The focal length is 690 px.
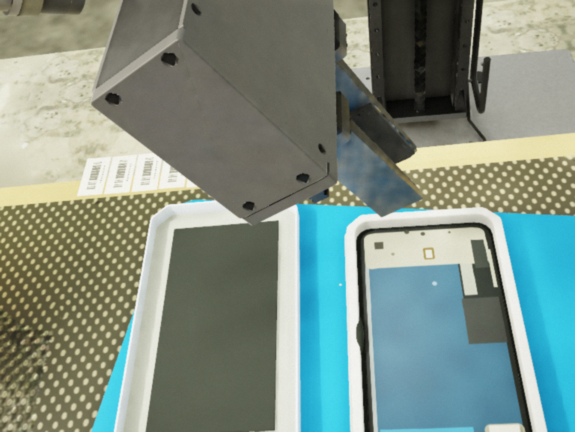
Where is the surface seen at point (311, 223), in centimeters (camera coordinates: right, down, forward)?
(1.4, 0.4, 41.8)

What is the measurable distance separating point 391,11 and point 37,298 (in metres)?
0.699

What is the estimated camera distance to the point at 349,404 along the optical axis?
1.121ft

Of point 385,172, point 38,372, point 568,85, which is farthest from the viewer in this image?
point 568,85

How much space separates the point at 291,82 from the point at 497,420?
0.183 metres

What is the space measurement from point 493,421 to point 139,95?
0.217 meters

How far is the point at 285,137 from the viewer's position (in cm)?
24.0

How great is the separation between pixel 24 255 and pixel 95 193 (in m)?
0.061

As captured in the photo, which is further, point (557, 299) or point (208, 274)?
point (208, 274)

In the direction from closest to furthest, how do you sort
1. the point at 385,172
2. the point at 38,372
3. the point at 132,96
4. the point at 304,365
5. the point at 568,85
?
the point at 132,96, the point at 385,172, the point at 304,365, the point at 38,372, the point at 568,85

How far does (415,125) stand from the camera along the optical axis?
109.2cm

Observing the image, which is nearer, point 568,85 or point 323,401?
point 323,401

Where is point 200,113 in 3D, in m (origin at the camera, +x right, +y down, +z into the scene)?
(-0.029, -0.034, 0.232)

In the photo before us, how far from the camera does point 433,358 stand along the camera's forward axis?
344 mm

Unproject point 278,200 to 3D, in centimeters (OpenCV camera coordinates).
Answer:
(-0.4, -0.6, 26.6)

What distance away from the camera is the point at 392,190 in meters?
0.347

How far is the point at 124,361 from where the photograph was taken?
37.5cm

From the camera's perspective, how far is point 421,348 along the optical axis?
0.348m

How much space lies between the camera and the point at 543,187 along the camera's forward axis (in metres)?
0.417

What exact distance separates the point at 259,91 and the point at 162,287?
19.5 cm

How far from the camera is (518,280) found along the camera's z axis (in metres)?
0.373

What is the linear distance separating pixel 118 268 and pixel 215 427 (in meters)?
0.127

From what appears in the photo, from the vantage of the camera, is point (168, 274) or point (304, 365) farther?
point (168, 274)
